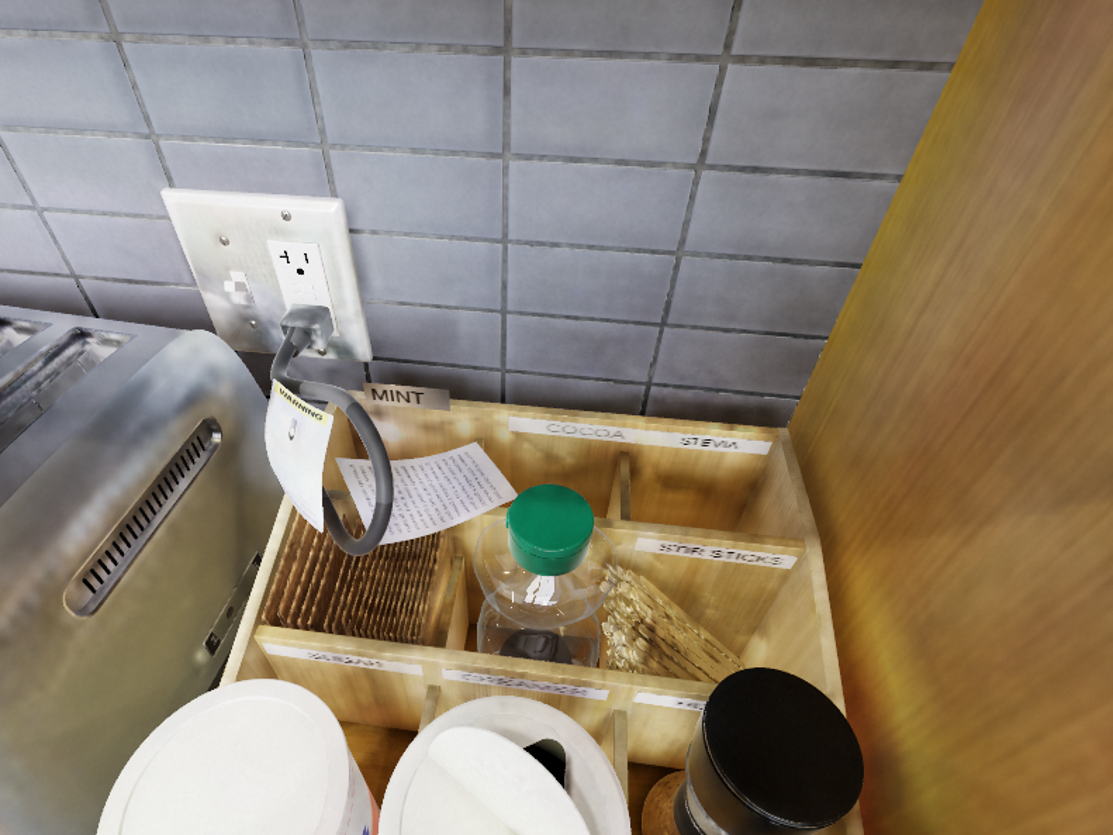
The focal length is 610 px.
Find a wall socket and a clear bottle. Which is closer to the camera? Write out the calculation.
Wall socket: at (286, 249), depth ≈ 36.3 cm
Clear bottle: at (574, 569), depth ≈ 28.4 cm
Comparison: 28.4 < 36.3
Closer to the camera: clear bottle
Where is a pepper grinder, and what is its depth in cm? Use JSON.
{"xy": [778, 769], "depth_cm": 22.7}
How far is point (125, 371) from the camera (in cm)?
31.4
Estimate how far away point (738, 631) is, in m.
0.391
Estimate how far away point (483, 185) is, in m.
0.328
